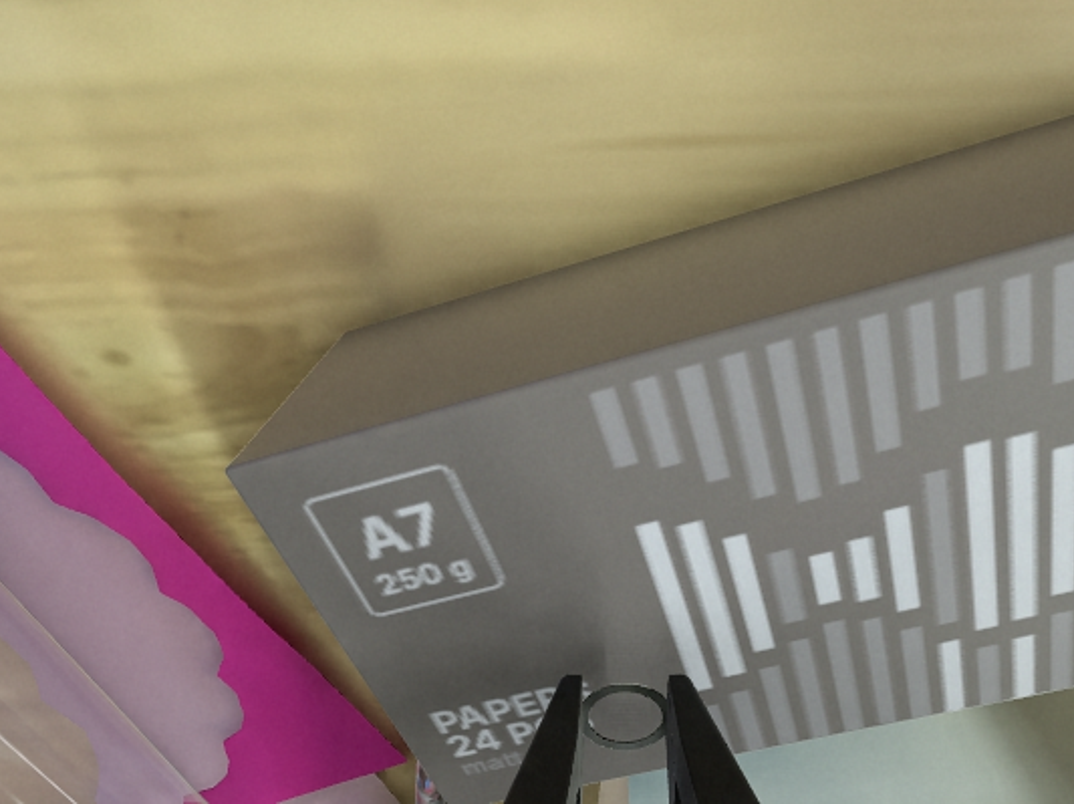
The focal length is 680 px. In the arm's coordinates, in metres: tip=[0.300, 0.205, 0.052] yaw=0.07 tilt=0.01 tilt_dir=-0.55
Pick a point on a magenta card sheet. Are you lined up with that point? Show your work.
Magenta card sheet: at (329, 742)
Spot straight below the gripper: (622, 642)
Gap right in the picture ≈ -0.091 m
Gap up in the picture ≈ -0.102 m
Picture right, in the arm's axes = (cos(yaw), sin(yaw)) = (cos(0.07), sin(0.07)) = (0.998, 0.070)
Picture up, in the arm's axes = (-sin(yaw), cos(yaw)) = (-0.070, 0.998)
Move = gap right · picture right + gap up · picture up = -0.091 · (0.998, 0.070) + (-0.102) · (-0.070, 0.998) = (-0.084, -0.108) m
New position = tip + move = (0.300, 0.205) + (-0.084, -0.108) = (0.216, 0.097) m
Length of the move = √((-0.084)² + (-0.108)²) = 0.137 m
Lined up (within 0.02 m)? 0.137 ≥ 0.02, so no
